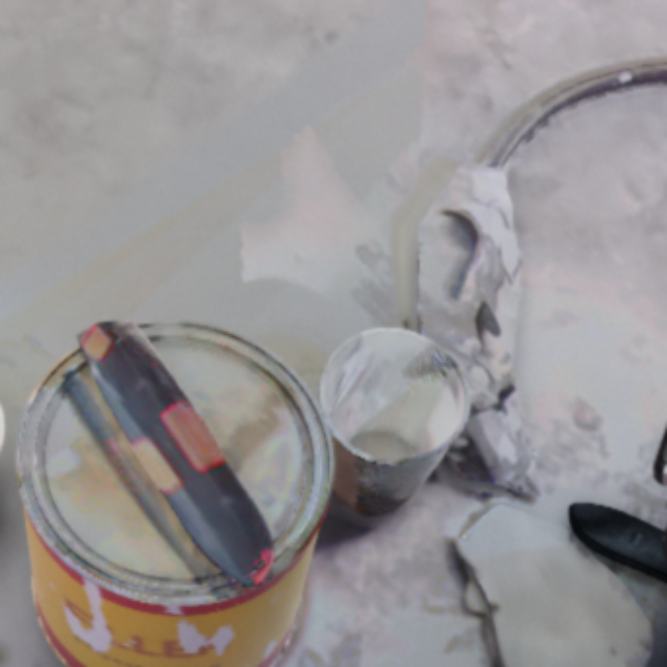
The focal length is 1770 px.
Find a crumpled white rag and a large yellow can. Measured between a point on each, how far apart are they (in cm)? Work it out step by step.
Crumpled white rag: at (457, 320), depth ≈ 117.4 cm
Large yellow can: at (112, 666), depth ≈ 102.3 cm
Gap in the image plane ≈ 29.4 cm
Depth gap = 117.4 - 102.3 = 15.1 cm
Straight-line distance = √(gap in the image plane² + depth gap²) = √(29.4² + 15.1²) = 33.1 cm
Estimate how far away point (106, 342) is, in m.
0.964
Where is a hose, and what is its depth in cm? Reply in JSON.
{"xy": [519, 133], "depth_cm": 127.4}
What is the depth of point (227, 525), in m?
0.921
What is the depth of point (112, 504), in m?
0.930
